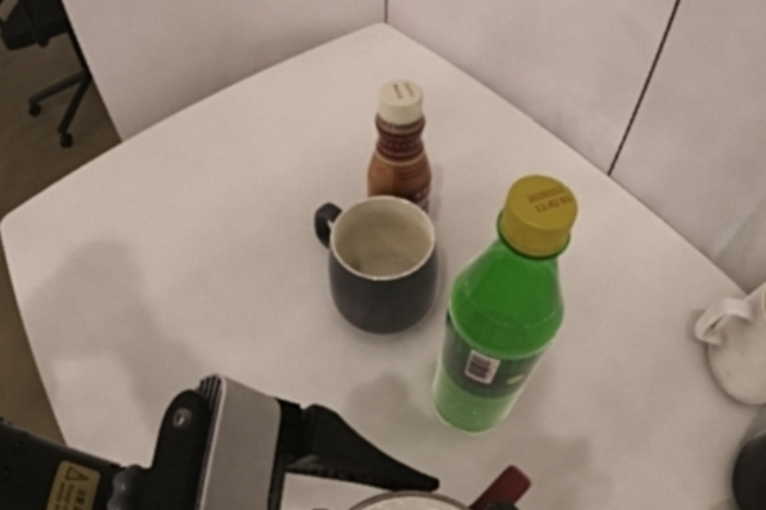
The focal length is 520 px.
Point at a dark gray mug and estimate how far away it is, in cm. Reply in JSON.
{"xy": [365, 261], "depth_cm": 47.2}
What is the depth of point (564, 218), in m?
0.20
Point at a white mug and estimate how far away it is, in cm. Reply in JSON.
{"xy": [743, 366], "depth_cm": 37.6}
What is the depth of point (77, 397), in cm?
39.1
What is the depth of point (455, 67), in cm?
66.1
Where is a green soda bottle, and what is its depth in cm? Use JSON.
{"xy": [501, 304], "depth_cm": 23.8}
